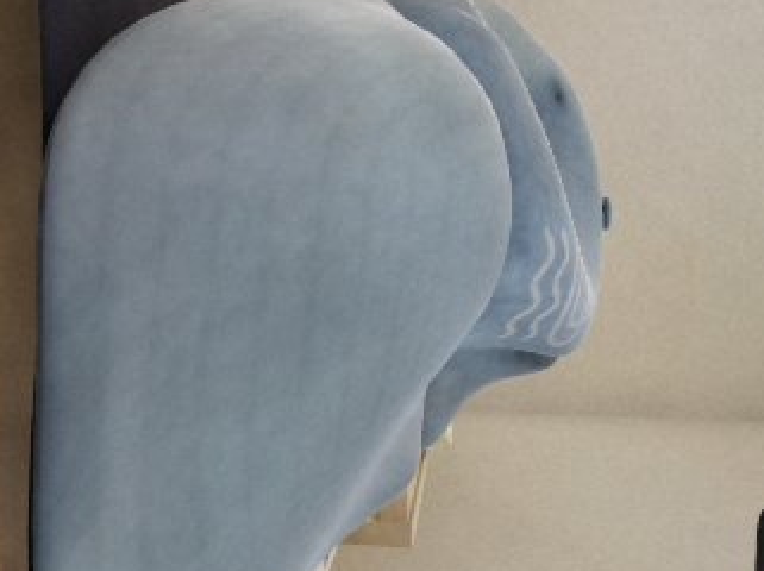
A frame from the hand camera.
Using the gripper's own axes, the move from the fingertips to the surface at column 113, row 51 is thirty-three millimetres left, sixty millimetres up and eight millimetres forward.
